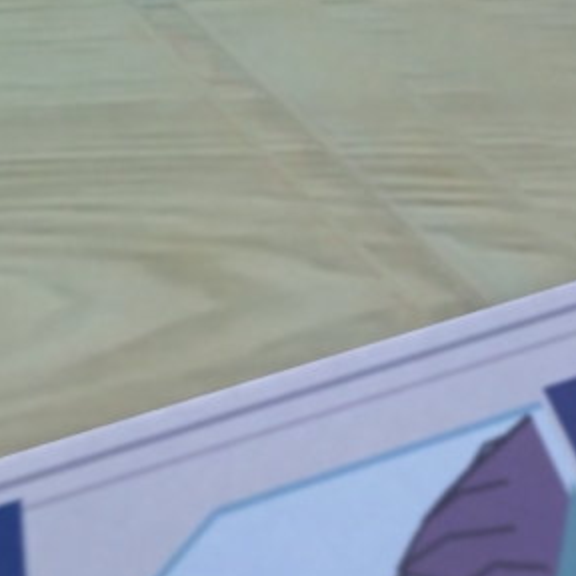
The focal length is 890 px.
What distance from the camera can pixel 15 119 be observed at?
0.256 metres

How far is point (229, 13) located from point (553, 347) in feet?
0.518

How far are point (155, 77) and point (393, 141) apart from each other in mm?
74

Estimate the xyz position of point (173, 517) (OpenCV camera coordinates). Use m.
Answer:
(-0.020, 0.042, 0.167)

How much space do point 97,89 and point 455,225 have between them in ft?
0.371

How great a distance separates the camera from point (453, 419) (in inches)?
6.81

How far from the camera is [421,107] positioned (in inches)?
9.57

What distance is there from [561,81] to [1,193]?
6.02 inches

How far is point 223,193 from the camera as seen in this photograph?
0.228 metres

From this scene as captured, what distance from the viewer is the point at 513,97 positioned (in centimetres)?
24.2

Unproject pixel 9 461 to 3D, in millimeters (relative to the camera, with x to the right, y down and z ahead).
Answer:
(-52, 33, 179)

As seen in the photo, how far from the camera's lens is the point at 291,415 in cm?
17.8

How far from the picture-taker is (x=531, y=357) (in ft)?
0.592

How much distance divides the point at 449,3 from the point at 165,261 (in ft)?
0.425

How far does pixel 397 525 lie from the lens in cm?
16.0

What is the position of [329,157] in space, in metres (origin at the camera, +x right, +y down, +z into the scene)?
(0.011, -0.034, 0.233)

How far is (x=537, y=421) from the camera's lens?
0.559 feet
